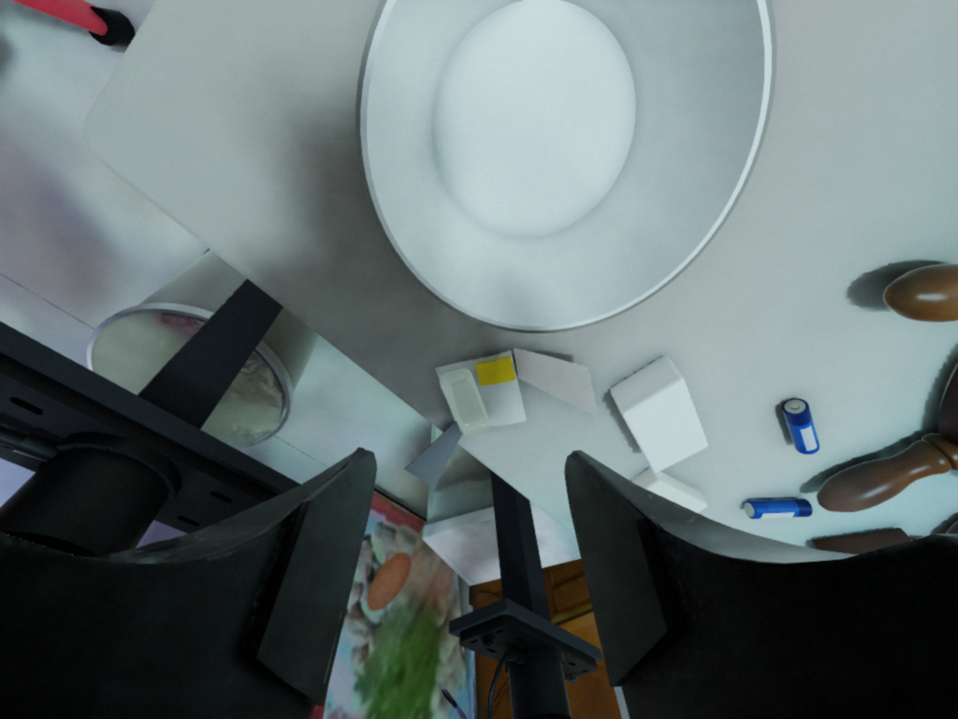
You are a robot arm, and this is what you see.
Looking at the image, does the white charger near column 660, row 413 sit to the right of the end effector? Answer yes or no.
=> yes
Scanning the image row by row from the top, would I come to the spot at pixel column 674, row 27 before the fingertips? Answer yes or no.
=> yes
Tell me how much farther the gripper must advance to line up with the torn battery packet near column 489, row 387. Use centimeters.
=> 8.5 cm
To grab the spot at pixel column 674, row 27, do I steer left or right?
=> right
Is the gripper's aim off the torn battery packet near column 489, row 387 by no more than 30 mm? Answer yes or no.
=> no
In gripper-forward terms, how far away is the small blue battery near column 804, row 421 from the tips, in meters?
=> 0.080 m
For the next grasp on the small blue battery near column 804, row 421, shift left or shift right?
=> right
